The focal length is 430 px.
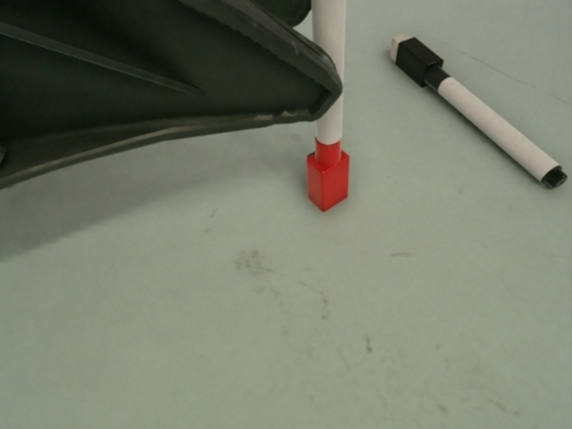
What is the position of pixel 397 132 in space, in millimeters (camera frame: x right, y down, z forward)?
(52, -38, 202)

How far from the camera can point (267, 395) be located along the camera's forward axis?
13.4cm

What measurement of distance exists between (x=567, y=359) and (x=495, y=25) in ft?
0.646

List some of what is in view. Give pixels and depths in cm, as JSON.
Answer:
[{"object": "white pen", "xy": [549, 176], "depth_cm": 17.1}, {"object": "red pen cap", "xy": [323, 169], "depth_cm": 15.8}, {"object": "black pen cap", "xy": [423, 71], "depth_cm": 21.3}]

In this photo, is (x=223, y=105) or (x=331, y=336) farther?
(x=331, y=336)

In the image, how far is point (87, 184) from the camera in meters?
0.197

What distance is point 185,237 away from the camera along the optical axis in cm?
17.4

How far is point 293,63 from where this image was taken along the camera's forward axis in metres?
0.095

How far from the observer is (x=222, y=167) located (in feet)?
0.644

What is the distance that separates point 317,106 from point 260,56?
0.063 feet

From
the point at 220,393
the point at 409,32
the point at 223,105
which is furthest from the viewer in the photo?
the point at 409,32

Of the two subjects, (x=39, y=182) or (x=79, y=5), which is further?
(x=39, y=182)

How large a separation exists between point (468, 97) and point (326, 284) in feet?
0.367

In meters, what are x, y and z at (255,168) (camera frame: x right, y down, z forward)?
(-0.014, -0.021, 0.194)

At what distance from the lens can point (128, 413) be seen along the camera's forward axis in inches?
5.26

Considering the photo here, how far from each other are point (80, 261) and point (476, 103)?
0.182 meters

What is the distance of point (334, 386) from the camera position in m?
0.134

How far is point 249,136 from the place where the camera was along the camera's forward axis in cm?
20.8
